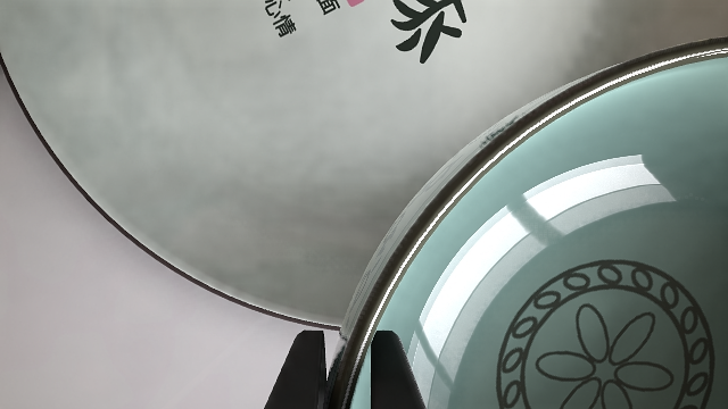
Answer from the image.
**How much farther from the camera is the spot at (303, 131) than the spot at (535, 341), in cm? Digits only.**
6

**What's the camera depth reading for the spot at (592, 0), in cm? Digits only.**
21

**depth of the spot at (484, 382)
(Unit: cm) Digits only.**
15

**How far off is the spot at (441, 76) from the spot at (535, 341), in cm? Digits only.**
8

**The spot at (118, 206) is how far from the camera, in cm? Digits only.**
18

